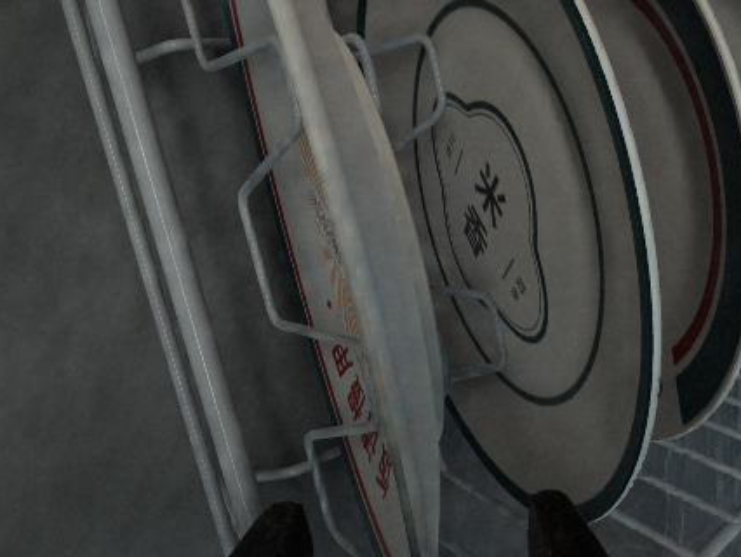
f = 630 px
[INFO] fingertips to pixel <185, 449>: 14.7 cm.
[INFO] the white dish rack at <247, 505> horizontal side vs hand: Left.
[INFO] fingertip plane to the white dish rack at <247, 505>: 1.1 cm.
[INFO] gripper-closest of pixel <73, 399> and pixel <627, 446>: Pixel <627, 446>.
